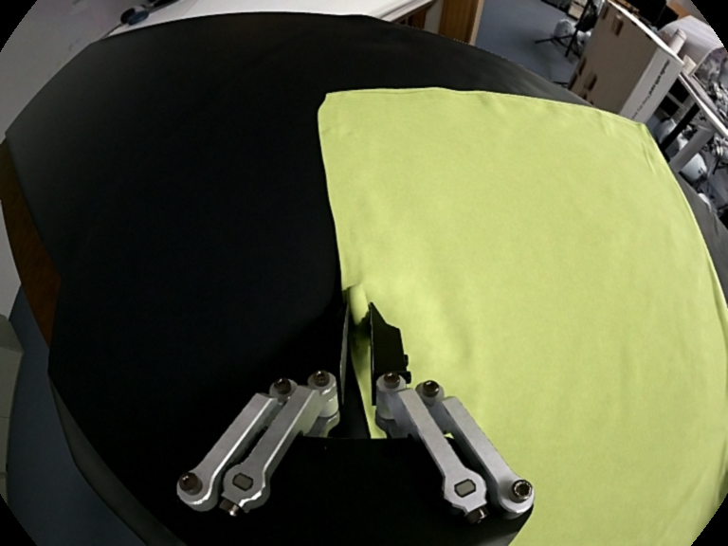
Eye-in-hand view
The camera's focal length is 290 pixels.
Is the point at (232, 109) more remote from the camera than the point at (608, 402)?
yes
quick q: the point at (630, 217) under 50 cm from the cam?
yes
Which one is farther, camera-wise: the point at (550, 127) or the point at (273, 52)?
the point at (273, 52)
From the camera, how far is the point at (210, 54)?
30.1 cm
